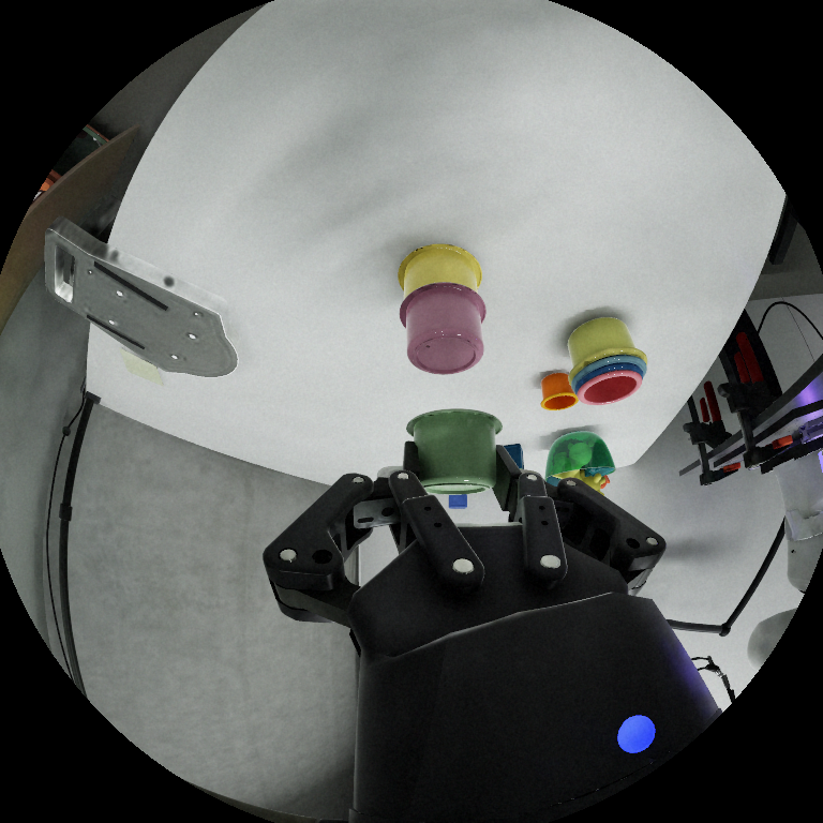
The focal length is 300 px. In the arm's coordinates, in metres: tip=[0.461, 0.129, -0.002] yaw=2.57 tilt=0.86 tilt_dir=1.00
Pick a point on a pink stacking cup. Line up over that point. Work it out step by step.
Pink stacking cup: pixel (431, 323)
Going straight down, the gripper lands at: (450, 365)
Error right in the image ≈ -0.017 m
Error up in the image ≈ 0.033 m
Image right, in the arm's axes = (cos(yaw), sin(yaw)) = (cos(2.57), sin(2.57)) = (-0.841, 0.541)
Image up, in the arm's axes = (-sin(yaw), cos(yaw)) = (-0.541, -0.841)
Move = error right × image right + error up × image up = -0.017 × (-0.841, 0.541) + 0.033 × (-0.541, -0.841) = (-0.004, -0.037) m
Goal = tip + move = (0.461, 0.129) + (-0.004, -0.037) = (0.457, 0.092) m
Length of the move = √((-0.004)² + (-0.037)²) = 0.037 m
Lined up to begin with (within 0.02 m)? 0.037 ≥ 0.02, so no
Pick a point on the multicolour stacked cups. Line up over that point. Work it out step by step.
Multicolour stacked cups: pixel (589, 343)
Going straight down, the gripper lands at: (450, 365)
Error right in the image ≈ 0.137 m
Error up in the image ≈ -0.019 m (as if seen from straight overhead; perspective puts the point's pixel above the landing spot)
Image right, in the arm's axes = (cos(yaw), sin(yaw)) = (cos(2.57), sin(2.57)) = (-0.841, 0.541)
Image up, in the arm's axes = (-sin(yaw), cos(yaw)) = (-0.541, -0.841)
Move = error right × image right + error up × image up = 0.137 × (-0.841, 0.541) + (-0.019) × (-0.541, -0.841) = (-0.105, 0.090) m
Goal = tip + move = (0.461, 0.129) + (-0.105, 0.090) = (0.356, 0.219) m
Length of the move = √((-0.105)² + 0.090²) = 0.138 m
Lined up to begin with (within 0.02 m)? 0.138 ≥ 0.02, so no
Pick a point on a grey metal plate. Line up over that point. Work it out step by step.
Grey metal plate: pixel (154, 316)
Going straight down, the gripper lands at: (450, 365)
Error right in the image ≈ -0.287 m
Error up in the image ≈ -0.004 m
Image right, in the arm's axes = (cos(yaw), sin(yaw)) = (cos(2.57), sin(2.57)) = (-0.841, 0.541)
Image up, in the arm's axes = (-sin(yaw), cos(yaw)) = (-0.541, -0.841)
Move = error right × image right + error up × image up = -0.287 × (-0.841, 0.541) + (-0.004) × (-0.541, -0.841) = (0.244, -0.152) m
Goal = tip + move = (0.461, 0.129) + (0.244, -0.152) = (0.705, -0.023) m
Length of the move = √(0.244² + (-0.152)²) = 0.287 m
Lined up to begin with (within 0.02 m)? 0.287 ≥ 0.02, so no
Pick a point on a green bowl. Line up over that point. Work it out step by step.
Green bowl: pixel (588, 445)
Going straight down, the gripper lands at: (450, 365)
Error right in the image ≈ 0.312 m
Error up in the image ≈ -0.286 m
Image right, in the arm's axes = (cos(yaw), sin(yaw)) = (cos(2.57), sin(2.57)) = (-0.841, 0.541)
Image up, in the arm's axes = (-sin(yaw), cos(yaw)) = (-0.541, -0.841)
Move = error right × image right + error up × image up = 0.312 × (-0.841, 0.541) + (-0.286) × (-0.541, -0.841) = (-0.108, 0.409) m
Goal = tip + move = (0.461, 0.129) + (-0.108, 0.409) = (0.353, 0.538) m
Length of the move = √((-0.108)² + 0.409²) = 0.423 m
Lined up to begin with (within 0.02 m)? 0.423 ≥ 0.02, so no
